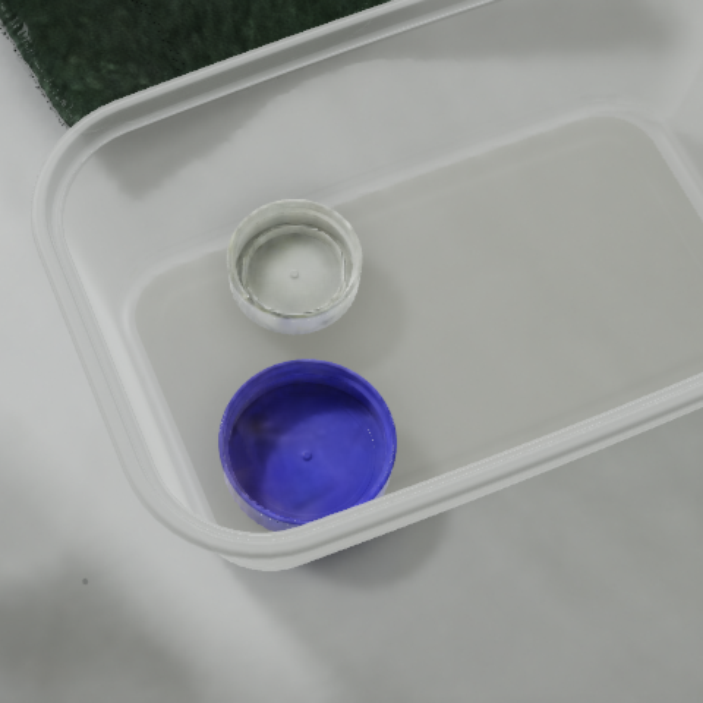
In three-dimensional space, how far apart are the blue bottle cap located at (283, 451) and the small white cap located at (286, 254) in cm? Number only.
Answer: 5.2
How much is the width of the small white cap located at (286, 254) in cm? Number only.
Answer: 3.2
